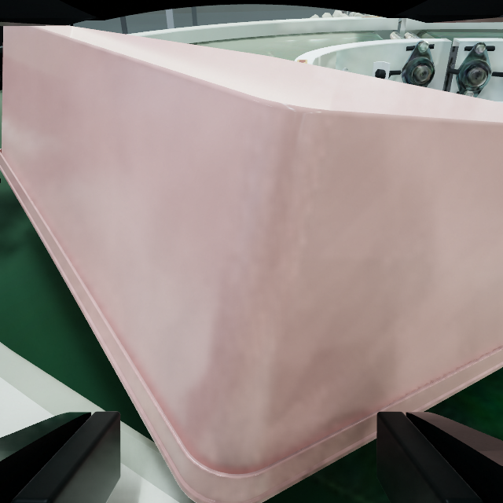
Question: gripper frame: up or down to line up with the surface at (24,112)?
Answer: up

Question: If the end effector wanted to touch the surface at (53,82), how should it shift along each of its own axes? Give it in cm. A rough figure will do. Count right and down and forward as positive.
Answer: -9, -13, 6

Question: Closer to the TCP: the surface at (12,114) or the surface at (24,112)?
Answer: surface at (24,112)

